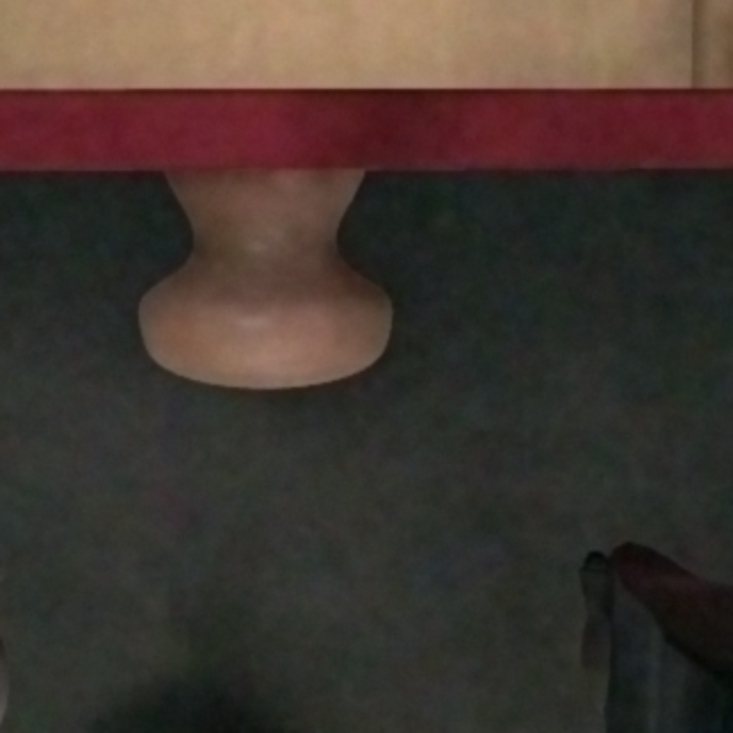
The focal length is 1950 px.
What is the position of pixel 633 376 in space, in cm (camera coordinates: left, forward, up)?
(-3.3, 24.1, -0.1)

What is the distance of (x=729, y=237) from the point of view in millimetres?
240

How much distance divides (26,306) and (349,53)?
0.165 feet

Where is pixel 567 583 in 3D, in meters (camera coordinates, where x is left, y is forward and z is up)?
(-0.025, 0.244, -0.027)

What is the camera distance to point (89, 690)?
9.47 inches

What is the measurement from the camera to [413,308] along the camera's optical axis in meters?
0.238

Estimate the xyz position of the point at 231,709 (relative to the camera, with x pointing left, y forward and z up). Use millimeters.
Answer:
(17, 242, -43)

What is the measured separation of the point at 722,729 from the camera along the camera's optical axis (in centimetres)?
12.4

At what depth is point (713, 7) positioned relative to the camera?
0.213 m

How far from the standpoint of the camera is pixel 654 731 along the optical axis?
132mm

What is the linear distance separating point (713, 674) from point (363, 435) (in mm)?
121

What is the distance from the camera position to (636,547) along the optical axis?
0.149 m

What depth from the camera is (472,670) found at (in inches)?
9.62

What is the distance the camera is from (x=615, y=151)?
0.138 meters
